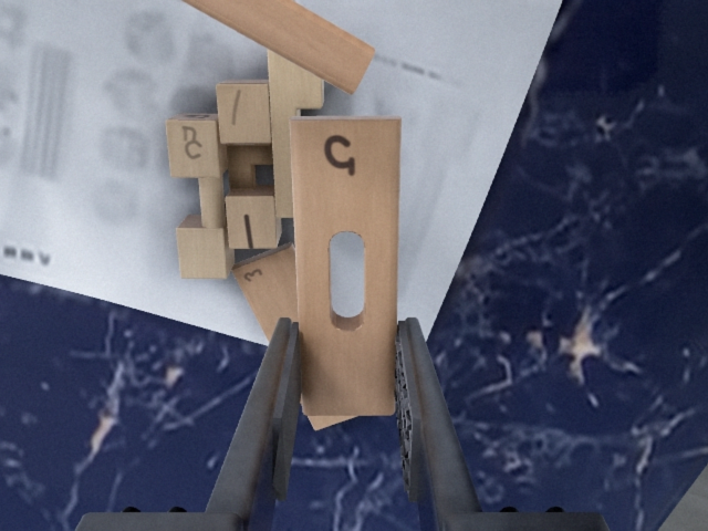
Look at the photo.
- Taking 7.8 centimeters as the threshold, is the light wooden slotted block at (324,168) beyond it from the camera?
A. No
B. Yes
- B.
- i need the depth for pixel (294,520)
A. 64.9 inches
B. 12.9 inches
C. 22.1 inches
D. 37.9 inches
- B.
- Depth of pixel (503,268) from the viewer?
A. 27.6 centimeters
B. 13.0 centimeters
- A.
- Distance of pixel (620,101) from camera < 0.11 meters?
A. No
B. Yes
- A.
